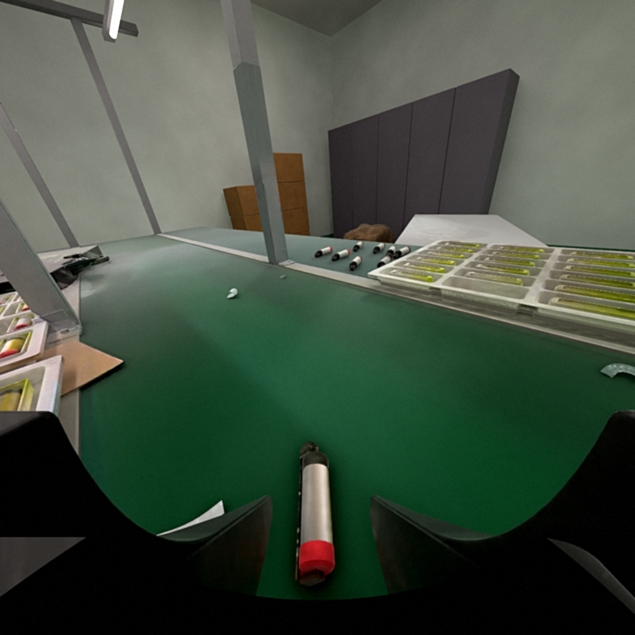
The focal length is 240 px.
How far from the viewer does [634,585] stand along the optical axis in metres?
0.021

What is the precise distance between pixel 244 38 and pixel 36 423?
2.285ft

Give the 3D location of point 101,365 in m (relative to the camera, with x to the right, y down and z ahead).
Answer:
(-0.261, 0.058, 0.285)

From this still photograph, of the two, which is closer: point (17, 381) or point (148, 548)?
point (148, 548)

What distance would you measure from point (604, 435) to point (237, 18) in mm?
714

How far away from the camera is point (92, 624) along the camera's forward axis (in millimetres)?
12

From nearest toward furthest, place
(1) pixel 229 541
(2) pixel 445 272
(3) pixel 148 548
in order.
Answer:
(3) pixel 148 548, (1) pixel 229 541, (2) pixel 445 272

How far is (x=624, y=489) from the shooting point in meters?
0.022

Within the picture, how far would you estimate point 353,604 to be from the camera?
0.012 m

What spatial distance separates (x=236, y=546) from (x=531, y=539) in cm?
6.9

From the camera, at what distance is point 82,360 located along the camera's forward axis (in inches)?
11.74

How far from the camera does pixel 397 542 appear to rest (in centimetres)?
7.4

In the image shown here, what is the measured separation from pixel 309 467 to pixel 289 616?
15.7cm

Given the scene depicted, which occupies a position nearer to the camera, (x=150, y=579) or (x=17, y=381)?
(x=150, y=579)

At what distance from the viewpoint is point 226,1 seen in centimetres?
42.7

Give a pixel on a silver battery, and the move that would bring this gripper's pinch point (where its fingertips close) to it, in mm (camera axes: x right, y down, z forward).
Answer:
[313,495], offset (-4, 14, 25)

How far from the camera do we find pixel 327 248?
68.6 centimetres

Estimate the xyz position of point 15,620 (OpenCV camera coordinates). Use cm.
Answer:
(-1.5, 1.5, 1.2)
